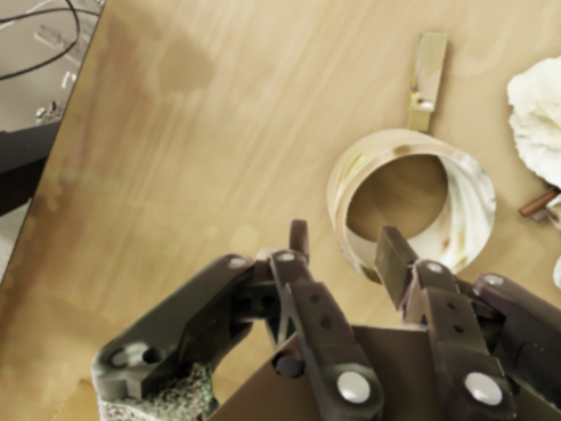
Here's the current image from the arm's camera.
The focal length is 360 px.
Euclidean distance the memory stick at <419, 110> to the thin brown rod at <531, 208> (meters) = 0.11
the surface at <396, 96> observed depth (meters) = 0.22
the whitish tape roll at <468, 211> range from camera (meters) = 0.22
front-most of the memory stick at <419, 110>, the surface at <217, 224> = memory stick at <419, 110>
